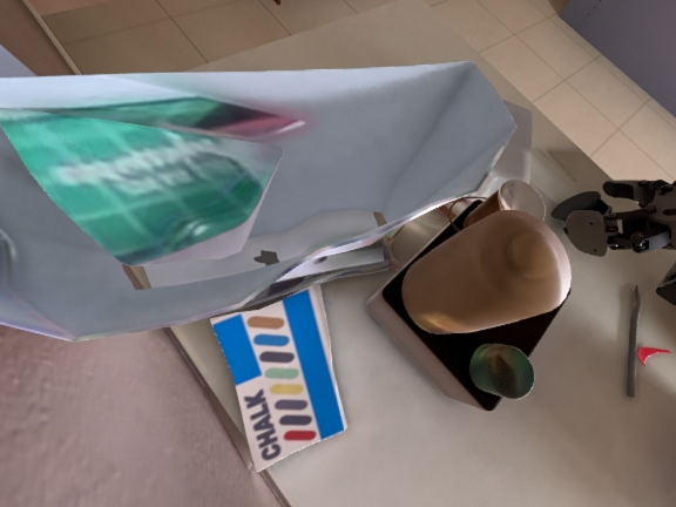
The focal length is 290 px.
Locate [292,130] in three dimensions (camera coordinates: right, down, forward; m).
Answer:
(-0.021, -0.065, 0.154)

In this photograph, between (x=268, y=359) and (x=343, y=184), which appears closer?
(x=343, y=184)

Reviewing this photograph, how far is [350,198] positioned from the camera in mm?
252

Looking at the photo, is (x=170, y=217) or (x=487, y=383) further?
(x=487, y=383)

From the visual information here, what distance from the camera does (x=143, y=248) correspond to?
0.12 metres

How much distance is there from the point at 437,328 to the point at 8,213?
0.792ft

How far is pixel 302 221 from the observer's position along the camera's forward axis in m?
0.28

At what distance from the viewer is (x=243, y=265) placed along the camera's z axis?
287 mm

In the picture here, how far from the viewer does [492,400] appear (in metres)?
0.23

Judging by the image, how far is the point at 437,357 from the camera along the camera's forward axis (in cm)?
23.4

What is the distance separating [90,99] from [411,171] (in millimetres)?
165

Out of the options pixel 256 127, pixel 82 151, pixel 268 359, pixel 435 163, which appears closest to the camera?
pixel 82 151

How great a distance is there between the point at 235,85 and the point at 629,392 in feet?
1.58

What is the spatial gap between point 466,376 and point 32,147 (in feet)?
0.91

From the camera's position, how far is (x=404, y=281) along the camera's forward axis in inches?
9.54

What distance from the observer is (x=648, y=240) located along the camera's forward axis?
25.0cm

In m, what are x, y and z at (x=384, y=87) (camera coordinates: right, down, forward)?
(0.025, -0.080, 0.132)

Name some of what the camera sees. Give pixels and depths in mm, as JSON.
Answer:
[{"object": "green packet", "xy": [178, 183], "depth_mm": 120}, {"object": "small dark green cylinder", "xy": [486, 365], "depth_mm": 203}, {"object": "grey pen", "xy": [630, 384], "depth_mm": 303}]
